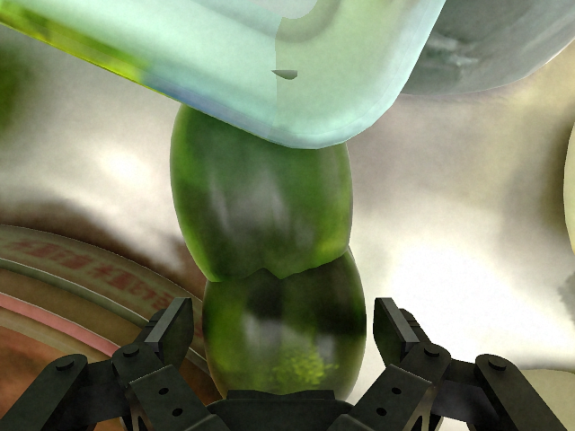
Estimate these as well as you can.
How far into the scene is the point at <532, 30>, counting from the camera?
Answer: 5.5 in
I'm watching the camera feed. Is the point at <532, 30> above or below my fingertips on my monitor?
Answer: above
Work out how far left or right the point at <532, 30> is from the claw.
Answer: right: 4.1 in
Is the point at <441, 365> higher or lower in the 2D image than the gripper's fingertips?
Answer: lower
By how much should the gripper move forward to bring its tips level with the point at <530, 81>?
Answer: 1.9 in
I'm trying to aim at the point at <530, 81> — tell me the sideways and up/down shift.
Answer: right: 5.3 in and up: 4.4 in
